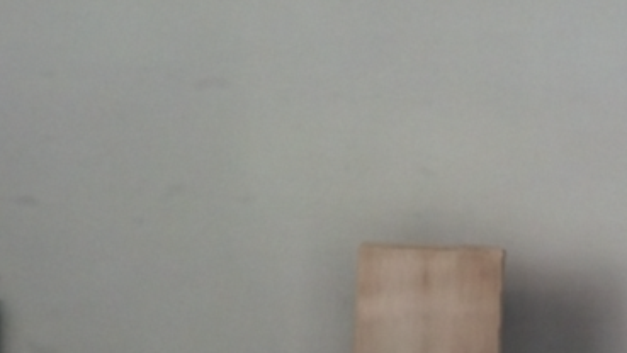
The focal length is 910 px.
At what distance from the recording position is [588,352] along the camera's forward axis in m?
0.132

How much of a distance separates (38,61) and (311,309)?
5.4 centimetres

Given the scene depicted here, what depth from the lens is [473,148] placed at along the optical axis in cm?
13.5

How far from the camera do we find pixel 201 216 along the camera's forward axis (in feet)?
0.455

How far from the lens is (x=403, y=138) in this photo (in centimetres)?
13.6

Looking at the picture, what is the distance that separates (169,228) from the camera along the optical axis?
13.9 cm

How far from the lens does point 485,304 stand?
10.4 cm

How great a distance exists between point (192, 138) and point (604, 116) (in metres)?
0.061

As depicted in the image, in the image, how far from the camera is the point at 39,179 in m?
0.141

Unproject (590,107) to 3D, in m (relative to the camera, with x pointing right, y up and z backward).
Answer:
(0.041, 0.010, -0.133)

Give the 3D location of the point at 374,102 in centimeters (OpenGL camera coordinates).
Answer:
(0.9, 1.1, -13.6)

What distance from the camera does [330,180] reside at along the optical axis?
0.449 ft

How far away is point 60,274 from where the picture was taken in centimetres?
14.1

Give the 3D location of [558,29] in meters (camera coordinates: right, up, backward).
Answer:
(0.036, 0.022, -0.133)

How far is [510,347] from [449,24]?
0.049 metres
